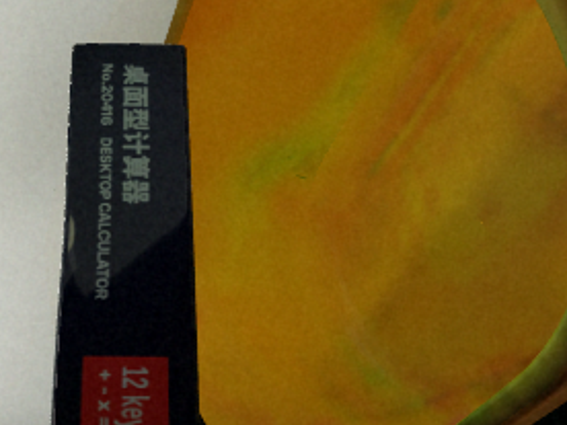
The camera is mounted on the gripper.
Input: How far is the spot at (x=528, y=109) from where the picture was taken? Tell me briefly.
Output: Maybe 0.368 metres.
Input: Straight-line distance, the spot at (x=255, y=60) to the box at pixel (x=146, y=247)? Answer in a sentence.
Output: That's roughly 0.193 metres.
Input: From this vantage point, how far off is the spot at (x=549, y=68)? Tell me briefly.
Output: Around 0.357 metres.
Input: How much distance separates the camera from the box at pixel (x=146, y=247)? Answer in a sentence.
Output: It's roughly 0.200 metres from the lens.
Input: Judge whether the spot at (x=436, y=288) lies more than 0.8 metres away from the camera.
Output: No.
